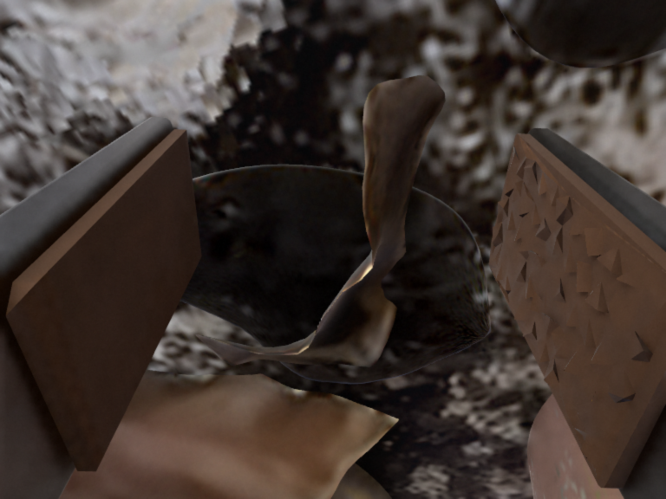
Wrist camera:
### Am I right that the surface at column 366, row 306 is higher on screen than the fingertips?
No.

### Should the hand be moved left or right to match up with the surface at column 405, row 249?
Right.

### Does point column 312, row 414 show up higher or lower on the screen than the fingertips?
Lower.

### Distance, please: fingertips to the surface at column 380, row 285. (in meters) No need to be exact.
0.03 m.

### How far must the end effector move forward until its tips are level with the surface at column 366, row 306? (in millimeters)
12 mm.

